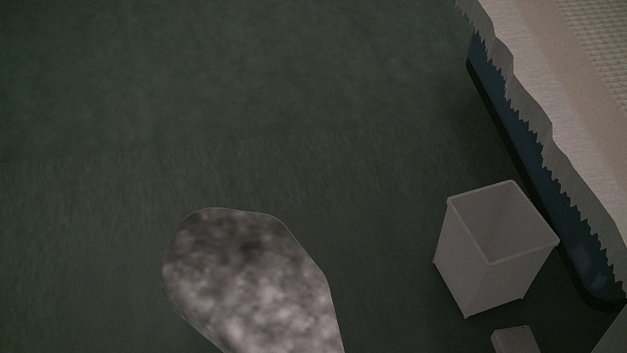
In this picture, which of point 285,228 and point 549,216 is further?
point 549,216

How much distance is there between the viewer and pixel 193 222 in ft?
3.010

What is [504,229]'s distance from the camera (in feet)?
4.691

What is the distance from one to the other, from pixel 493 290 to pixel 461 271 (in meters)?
0.065

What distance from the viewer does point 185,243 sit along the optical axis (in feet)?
2.938

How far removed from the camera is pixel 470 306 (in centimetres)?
135.6

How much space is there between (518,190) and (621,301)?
0.260 meters

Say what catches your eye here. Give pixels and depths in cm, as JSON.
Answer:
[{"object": "grey storage box", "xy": [474, 260], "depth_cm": 129.2}]

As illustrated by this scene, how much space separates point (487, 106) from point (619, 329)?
757 mm

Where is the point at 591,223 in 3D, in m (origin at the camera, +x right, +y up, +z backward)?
(0.236, -0.040, -0.631)

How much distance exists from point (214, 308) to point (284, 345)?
0.091 meters

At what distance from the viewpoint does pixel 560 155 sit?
0.653 metres

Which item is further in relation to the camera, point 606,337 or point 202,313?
point 606,337

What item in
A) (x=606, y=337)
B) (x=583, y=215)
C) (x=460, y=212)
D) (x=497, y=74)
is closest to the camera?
(x=583, y=215)

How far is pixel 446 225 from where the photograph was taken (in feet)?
4.486

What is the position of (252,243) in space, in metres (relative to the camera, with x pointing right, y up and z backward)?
(-0.074, -0.082, -0.903)

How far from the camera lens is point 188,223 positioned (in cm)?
91.6

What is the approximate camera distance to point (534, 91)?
2.295 ft
